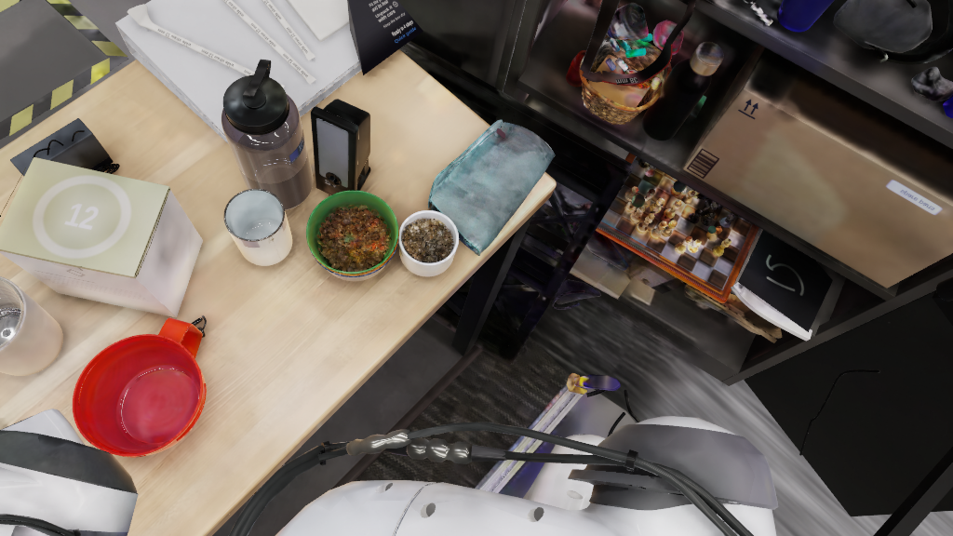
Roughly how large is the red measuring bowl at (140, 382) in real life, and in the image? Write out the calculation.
Physical size ≈ 14.1 cm
Opposite edges: (121, 339), (170, 447)
Size in pixels = sqrt((170 - 121)^2 + (447 - 339)^2) = 119 px
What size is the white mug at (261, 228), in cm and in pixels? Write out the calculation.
Physical size ≈ 10.7 cm
Opposite edges: (241, 191), (279, 261)
Size in pixels = sqrt((279 - 241)^2 + (261 - 191)^2) = 80 px
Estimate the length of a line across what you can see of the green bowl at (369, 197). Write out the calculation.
Physical size ≈ 11.9 cm
Opposite edges: (306, 231), (398, 231)
Size in pixels = 398 - 306 = 92 px
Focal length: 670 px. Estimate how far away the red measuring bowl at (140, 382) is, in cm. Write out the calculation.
Distance = focal length * physical size / size in pixels = 670 * 14.1 / 119 = 79.4 cm
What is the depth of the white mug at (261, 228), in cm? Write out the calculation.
Distance = focal length * physical size / size in pixels = 670 * 10.7 / 80 = 89.6 cm
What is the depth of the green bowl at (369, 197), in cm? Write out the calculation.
Distance = focal length * physical size / size in pixels = 670 * 11.9 / 92 = 86.7 cm
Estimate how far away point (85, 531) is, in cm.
39.8
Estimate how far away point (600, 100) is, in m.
1.28
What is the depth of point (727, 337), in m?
1.92
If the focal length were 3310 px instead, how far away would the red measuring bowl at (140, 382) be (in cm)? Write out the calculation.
Distance = focal length * physical size / size in pixels = 3310 * 14.1 / 119 = 392.2 cm
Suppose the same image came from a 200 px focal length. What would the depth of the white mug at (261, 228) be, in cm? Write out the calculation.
Distance = focal length * physical size / size in pixels = 200 * 10.7 / 80 = 26.8 cm
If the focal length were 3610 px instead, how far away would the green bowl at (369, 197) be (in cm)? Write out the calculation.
Distance = focal length * physical size / size in pixels = 3610 * 11.9 / 92 = 466.9 cm
